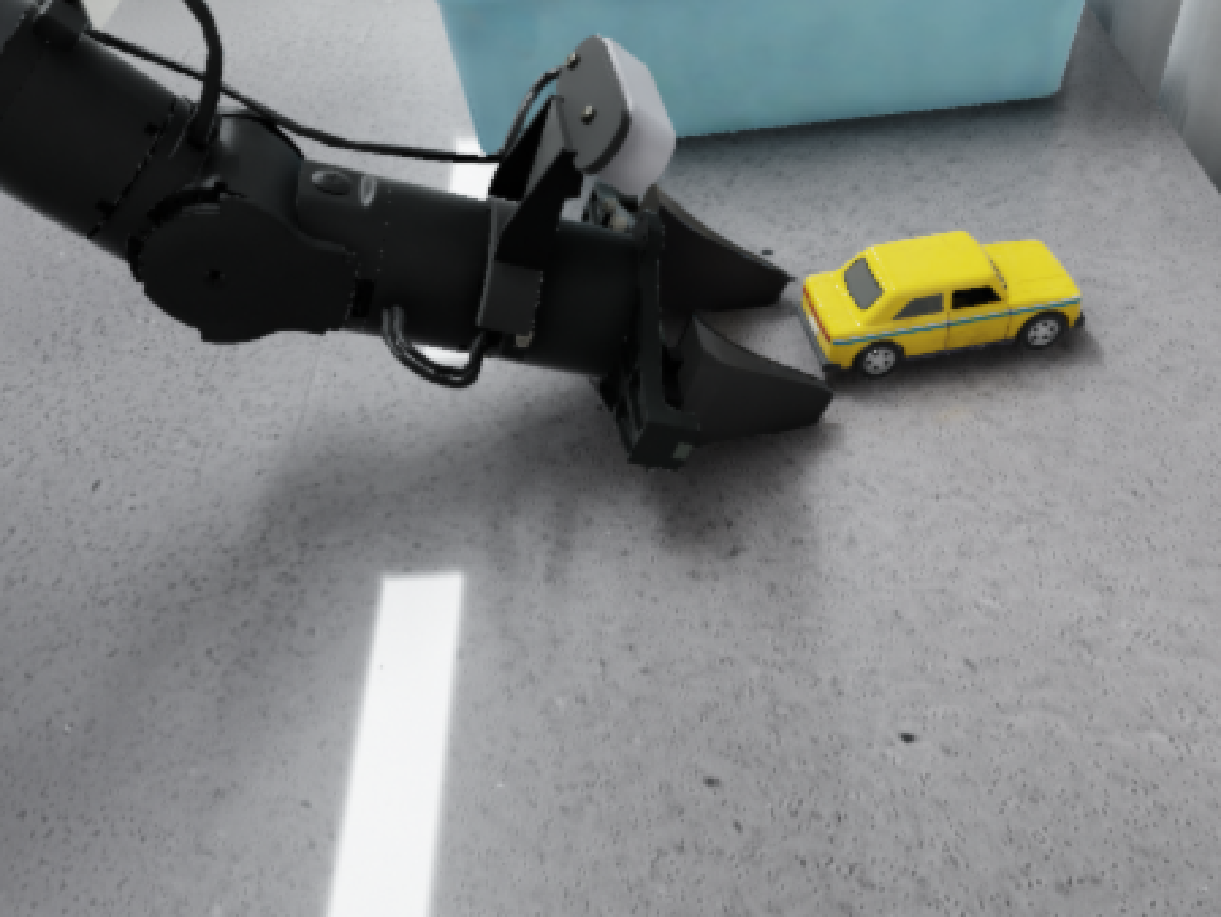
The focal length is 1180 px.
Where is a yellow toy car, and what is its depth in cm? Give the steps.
Location: (967, 302)
Edges: (801, 325), (1071, 276)
Size in the image = sqrt((1071 - 801)**2 + (325 - 276)**2) = 274 px
Physical size ~ 10.5 cm
Depth = focal length * physical size / size in the image = 1180 * 10.5 / 274 = 45.2 cm
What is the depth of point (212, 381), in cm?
50.6
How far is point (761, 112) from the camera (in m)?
0.596
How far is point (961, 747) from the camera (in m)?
0.347
